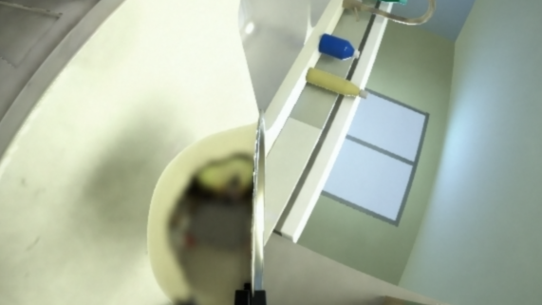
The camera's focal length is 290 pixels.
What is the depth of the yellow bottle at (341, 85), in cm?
87.9
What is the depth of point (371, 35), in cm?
97.0
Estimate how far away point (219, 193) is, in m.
0.15
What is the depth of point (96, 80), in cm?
22.3
